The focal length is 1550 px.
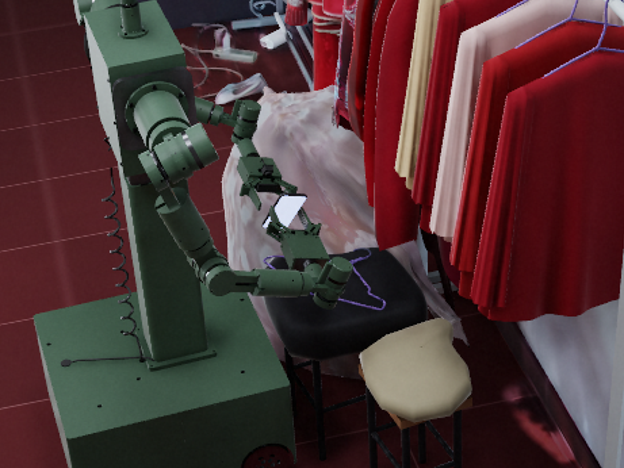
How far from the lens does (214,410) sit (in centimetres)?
384.3

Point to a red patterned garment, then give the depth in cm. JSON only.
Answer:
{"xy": [348, 37], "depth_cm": 374.7}

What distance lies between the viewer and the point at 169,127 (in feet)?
10.762

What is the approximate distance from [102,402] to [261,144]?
2.835 feet

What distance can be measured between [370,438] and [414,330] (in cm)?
33.0

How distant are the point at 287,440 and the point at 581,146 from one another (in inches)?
54.61

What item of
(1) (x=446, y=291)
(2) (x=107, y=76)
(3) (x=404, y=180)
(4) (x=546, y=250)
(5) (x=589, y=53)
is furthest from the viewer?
(1) (x=446, y=291)

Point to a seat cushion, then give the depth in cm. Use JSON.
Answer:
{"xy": [418, 359], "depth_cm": 371.4}

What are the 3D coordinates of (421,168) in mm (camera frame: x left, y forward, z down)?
(-236, 3336, -141)

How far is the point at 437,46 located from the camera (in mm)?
3190

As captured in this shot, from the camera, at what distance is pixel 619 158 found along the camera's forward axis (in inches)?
116.50

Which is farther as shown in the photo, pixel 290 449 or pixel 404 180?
pixel 290 449

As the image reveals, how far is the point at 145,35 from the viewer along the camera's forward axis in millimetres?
3516

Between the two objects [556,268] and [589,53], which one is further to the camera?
[556,268]

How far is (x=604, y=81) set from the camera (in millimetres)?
2860

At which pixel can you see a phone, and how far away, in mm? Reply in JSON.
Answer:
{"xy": [291, 203], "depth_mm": 3851}

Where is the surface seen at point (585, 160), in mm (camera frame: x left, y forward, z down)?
(-515, 2922, -139)

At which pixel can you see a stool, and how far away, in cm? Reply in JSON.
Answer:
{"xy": [455, 455], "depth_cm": 380.9}

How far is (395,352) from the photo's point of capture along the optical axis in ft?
12.288

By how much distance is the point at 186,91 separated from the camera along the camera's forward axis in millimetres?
3442

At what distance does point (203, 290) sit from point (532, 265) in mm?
1418
